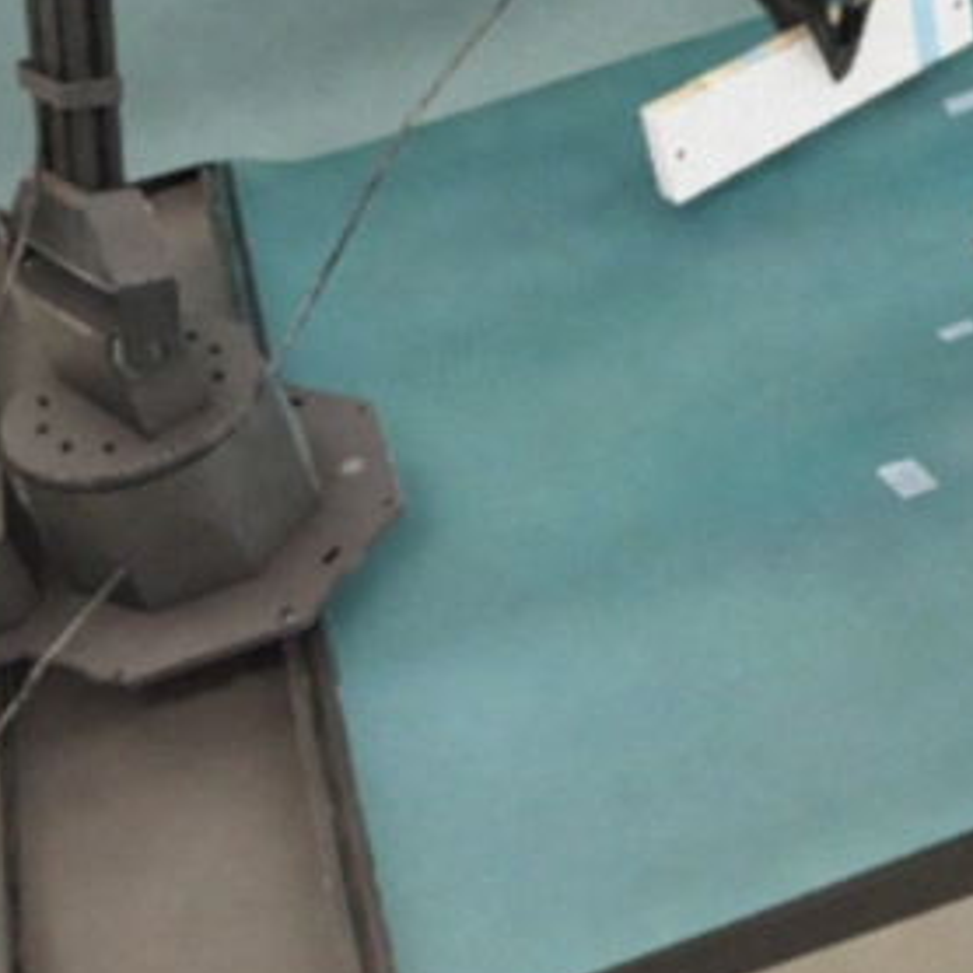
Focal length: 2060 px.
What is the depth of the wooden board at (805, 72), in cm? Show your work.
Actual size ≈ 5.6 cm
Edges: (785, 35), (830, 118)
Apparent size = √((830 - 785)² + (118 - 35)²) = 94 px
Distance from the camera = focal length × actual size / apparent size = 2060 × 5.6 / 94 = 122.7 cm
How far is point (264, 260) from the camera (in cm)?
122.1
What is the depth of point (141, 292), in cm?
87.4
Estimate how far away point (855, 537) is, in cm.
96.2
